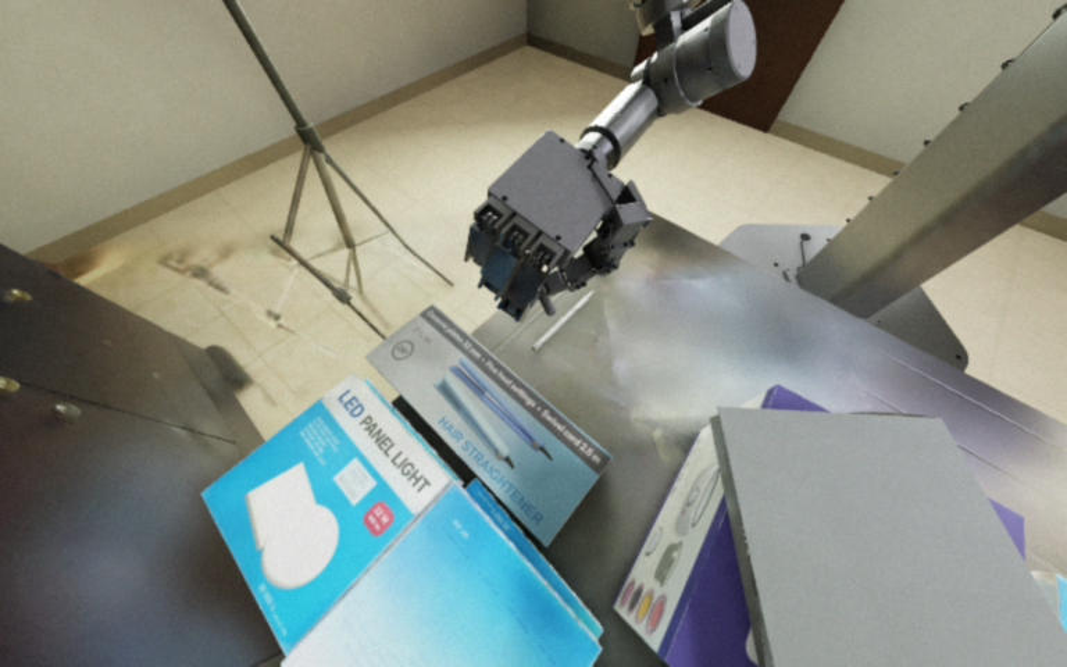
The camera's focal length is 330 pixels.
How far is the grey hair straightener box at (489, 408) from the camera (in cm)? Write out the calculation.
Actual size ~ 29.0 cm
Edges: (407, 322), (579, 502)
Apparent size = sqrt((579 - 407)**2 + (502 - 322)**2) = 249 px
Distance = focal length * actual size / apparent size = 330 * 29.0 / 249 = 38.4 cm
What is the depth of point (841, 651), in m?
0.168
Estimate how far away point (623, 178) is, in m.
1.768
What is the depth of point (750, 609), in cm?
19.5
